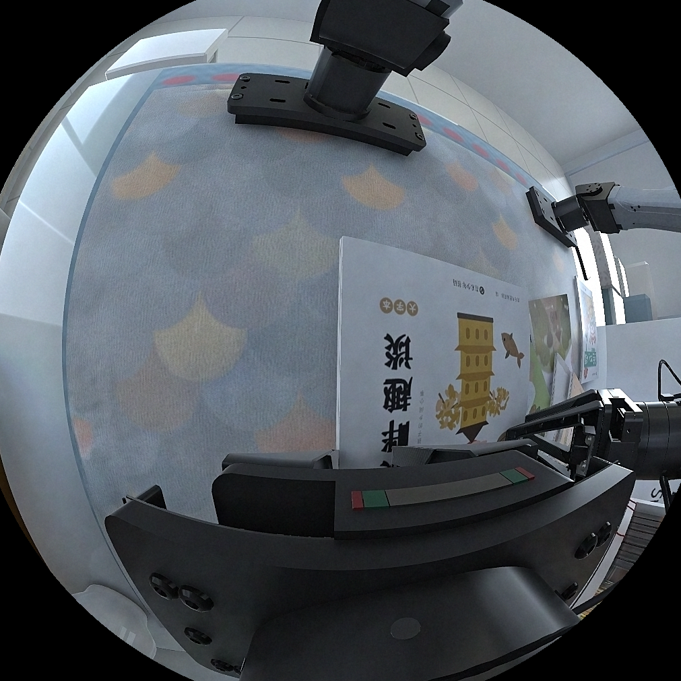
[request] What's the depth of the spot at column 329, row 439 in this frame? Tell me briefly.
[reply] Somewhere near 17.5 cm.
[request] Along the viewing direction, how far away is the spot at column 155, row 408? Tell me briefly.
[reply] Maybe 13.5 cm.
[request] Work out whether the spot at column 186, row 360 or the spot at column 501, row 205 is the more distant one. Tell me briefly.
[reply] Looks like the spot at column 501, row 205.
[request] Compute the depth of the spot at column 284, row 123 in camera coordinates. Tell me briefly.
[reply] Estimated at 17.1 cm.
[request] Compute the depth of the spot at column 164, row 390 in camera coordinates. Tell me briefly.
[reply] Close to 13.8 cm.
[request] The spot at column 199, row 331 — depth? Tell me briefly.
[reply] About 14.9 cm.
